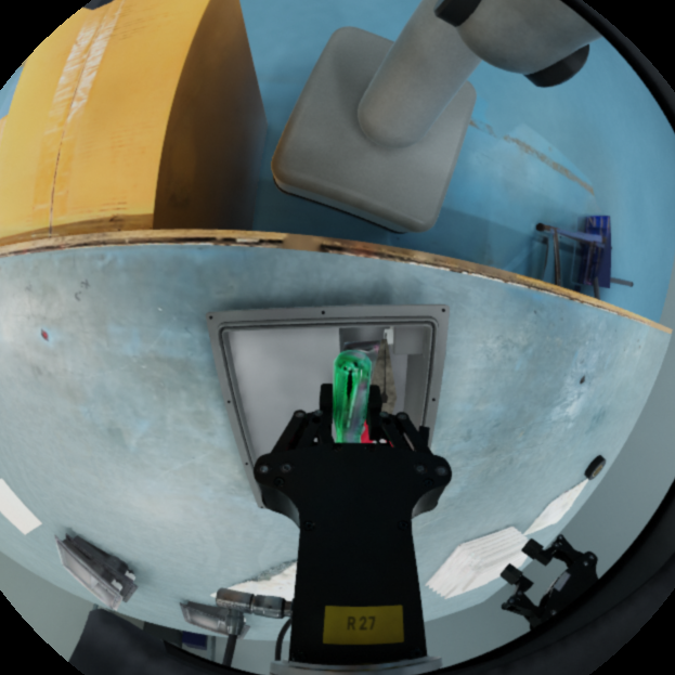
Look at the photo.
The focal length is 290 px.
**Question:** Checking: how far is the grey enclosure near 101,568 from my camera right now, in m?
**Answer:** 0.281

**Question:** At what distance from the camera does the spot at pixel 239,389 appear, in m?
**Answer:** 0.218

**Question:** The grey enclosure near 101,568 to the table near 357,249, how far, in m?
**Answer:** 0.676

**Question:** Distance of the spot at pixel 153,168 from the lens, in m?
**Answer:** 0.213

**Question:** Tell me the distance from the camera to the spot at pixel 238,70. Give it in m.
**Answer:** 0.338

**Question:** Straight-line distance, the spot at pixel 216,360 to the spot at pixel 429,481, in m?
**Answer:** 0.169

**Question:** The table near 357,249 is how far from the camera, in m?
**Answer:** 0.212

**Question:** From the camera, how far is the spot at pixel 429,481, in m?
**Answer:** 0.111

